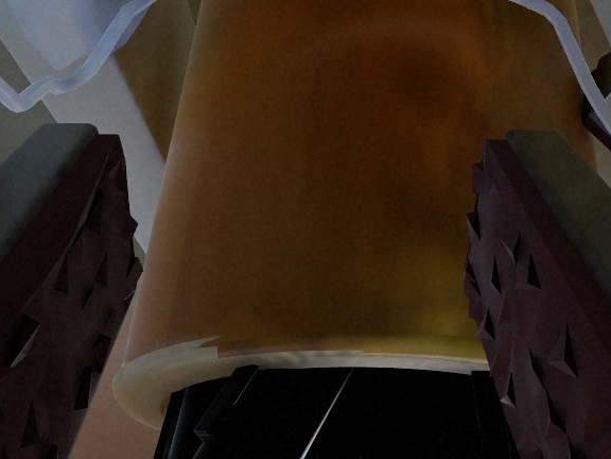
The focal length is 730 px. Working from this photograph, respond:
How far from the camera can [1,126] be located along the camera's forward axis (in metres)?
1.297

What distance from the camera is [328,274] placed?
0.346ft

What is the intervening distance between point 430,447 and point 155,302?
6.7 centimetres

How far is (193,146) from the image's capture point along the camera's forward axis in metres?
0.134

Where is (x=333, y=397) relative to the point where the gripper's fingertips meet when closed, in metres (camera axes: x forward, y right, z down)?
(0.042, 0.005, 0.028)

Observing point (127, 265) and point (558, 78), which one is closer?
point (127, 265)

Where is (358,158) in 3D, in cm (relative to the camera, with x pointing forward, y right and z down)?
(11.4, 0.8, -1.1)

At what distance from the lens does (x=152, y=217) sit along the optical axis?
0.200 metres

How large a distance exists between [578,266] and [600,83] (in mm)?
103

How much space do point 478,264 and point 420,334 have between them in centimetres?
3.4

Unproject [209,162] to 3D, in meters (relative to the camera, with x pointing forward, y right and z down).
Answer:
(0.127, -0.017, -0.012)

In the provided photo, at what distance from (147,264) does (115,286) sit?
70 mm

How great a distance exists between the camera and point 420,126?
11.6 centimetres

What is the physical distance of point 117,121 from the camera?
6.26 inches

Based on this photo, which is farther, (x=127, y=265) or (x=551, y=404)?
(x=127, y=265)

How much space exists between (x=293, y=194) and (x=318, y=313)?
21mm

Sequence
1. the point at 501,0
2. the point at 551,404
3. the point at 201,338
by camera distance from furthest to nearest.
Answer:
the point at 501,0, the point at 201,338, the point at 551,404

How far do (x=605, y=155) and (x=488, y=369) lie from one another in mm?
176

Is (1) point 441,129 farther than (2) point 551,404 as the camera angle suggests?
Yes

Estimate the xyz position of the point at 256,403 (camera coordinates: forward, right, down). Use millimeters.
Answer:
(107, -7, 25)

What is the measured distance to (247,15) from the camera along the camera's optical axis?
0.140 metres

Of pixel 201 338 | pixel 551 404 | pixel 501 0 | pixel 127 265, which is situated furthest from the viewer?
pixel 501 0

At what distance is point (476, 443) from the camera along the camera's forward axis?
0.352ft

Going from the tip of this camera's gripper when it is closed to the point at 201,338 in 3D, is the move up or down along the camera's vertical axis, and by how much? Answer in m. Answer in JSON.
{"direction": "down", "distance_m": 0.018}

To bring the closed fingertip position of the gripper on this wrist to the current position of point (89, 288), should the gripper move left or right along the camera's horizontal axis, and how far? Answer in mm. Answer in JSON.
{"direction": "left", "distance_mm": 17}

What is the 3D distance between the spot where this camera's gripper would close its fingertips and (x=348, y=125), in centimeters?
4.8

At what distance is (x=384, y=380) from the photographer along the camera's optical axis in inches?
6.07
